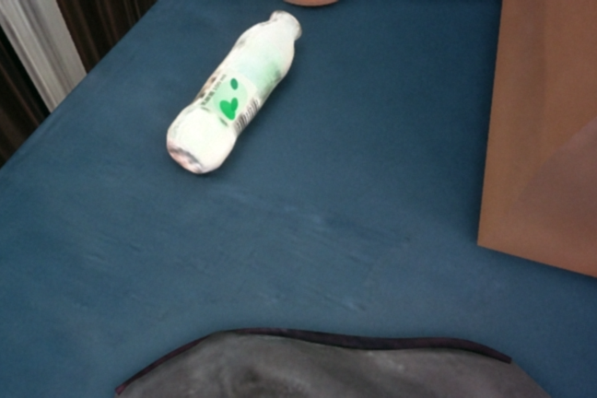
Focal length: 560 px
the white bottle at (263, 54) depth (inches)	13.0
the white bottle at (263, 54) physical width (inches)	1.4
